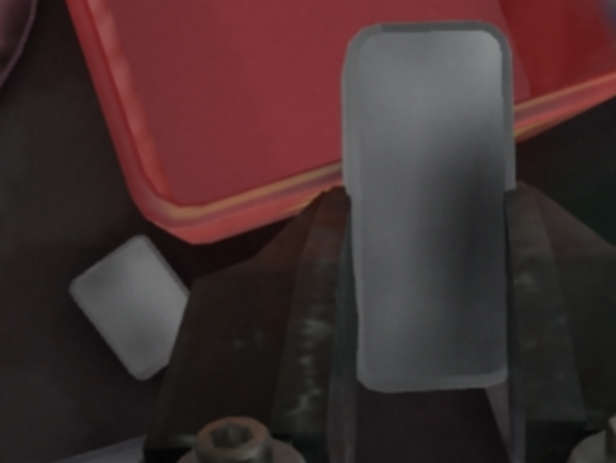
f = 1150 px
1. Out of the point at (253, 169) and the point at (376, 335), which is closer in?
The point at (376, 335).
2. The small grey block at (130, 303) vs the point at (599, 328), which is nearer the lens?
The point at (599, 328).
3. Work out how far the point at (210, 41) is from the camera's viewpoint.
22.7 centimetres.
